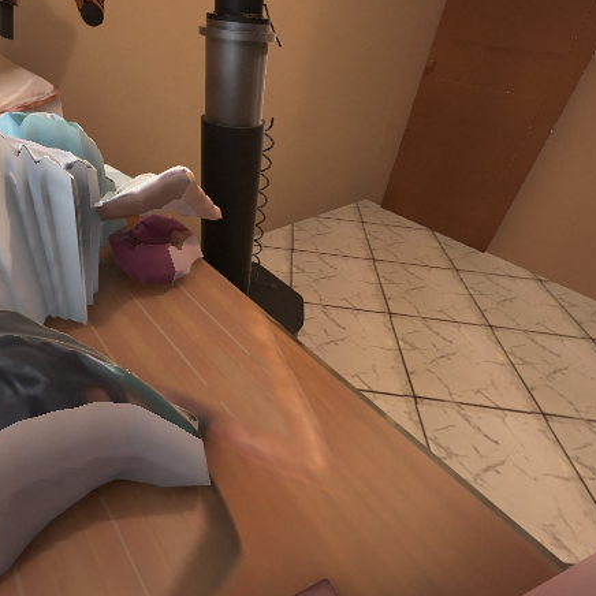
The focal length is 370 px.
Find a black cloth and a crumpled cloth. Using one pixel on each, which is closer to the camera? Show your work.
Black cloth: pixel (3, 410), depth ≈ 15.2 cm
Crumpled cloth: pixel (129, 198), depth ≈ 28.4 cm
Comparison: 15.2 < 28.4
Closer to the camera: black cloth
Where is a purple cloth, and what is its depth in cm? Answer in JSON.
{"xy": [166, 249], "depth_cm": 33.8}
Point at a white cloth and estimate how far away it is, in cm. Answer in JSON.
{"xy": [33, 242], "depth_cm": 26.2}
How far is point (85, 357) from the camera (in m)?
0.202
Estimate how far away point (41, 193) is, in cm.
23.7
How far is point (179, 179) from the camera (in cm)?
27.7
